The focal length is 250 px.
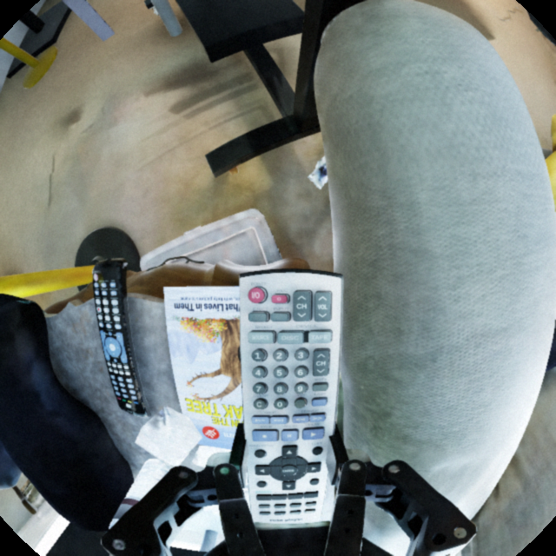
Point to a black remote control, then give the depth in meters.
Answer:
(128,397), 0.256 meters

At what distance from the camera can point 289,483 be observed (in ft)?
0.384

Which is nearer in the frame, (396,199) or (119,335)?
(396,199)

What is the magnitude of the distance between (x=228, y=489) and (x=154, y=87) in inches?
47.08

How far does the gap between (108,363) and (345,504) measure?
302 millimetres

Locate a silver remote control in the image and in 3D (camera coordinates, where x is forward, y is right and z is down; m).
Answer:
(272,347), at (0.118, -0.003, 0.034)

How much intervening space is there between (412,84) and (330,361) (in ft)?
0.612

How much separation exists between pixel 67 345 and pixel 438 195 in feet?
1.545

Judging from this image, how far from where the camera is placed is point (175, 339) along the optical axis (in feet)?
0.872

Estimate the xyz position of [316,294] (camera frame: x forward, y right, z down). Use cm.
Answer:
(11.7, 1.8, 0.8)

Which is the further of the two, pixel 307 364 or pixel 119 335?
pixel 119 335

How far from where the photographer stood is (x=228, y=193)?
2.621ft

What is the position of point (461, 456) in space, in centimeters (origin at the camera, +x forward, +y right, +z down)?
(13.4, 15.5, 15.1)

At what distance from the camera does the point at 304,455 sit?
119 millimetres

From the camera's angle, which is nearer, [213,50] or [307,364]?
[307,364]

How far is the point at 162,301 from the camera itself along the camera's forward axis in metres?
0.271

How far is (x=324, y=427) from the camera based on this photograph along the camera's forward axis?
120 mm

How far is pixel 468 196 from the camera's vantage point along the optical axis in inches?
4.70

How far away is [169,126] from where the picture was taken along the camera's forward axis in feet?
2.508
